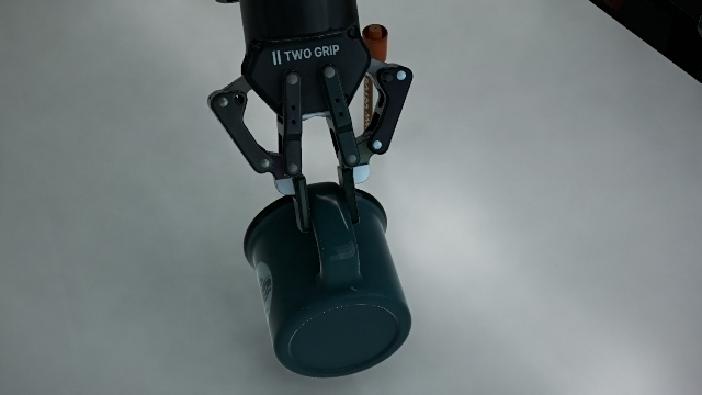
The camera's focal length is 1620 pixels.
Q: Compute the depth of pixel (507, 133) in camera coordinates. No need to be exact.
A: 132 cm
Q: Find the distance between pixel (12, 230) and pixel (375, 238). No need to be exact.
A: 32 cm
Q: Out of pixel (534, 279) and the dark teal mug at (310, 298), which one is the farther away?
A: pixel (534, 279)
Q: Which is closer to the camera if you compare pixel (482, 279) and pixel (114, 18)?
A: pixel (482, 279)
